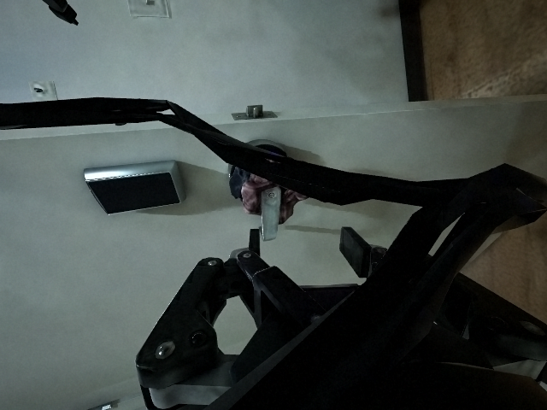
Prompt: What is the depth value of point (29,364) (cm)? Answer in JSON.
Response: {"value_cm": 44.1}

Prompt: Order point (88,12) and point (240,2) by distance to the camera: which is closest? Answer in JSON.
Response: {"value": "point (88,12)"}

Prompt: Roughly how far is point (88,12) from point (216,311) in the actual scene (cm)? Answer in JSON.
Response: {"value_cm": 104.5}

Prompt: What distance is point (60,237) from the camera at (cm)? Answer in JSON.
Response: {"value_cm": 28.0}

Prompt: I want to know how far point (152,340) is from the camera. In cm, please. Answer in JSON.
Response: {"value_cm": 6.7}

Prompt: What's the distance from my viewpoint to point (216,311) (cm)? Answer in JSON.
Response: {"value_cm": 10.7}

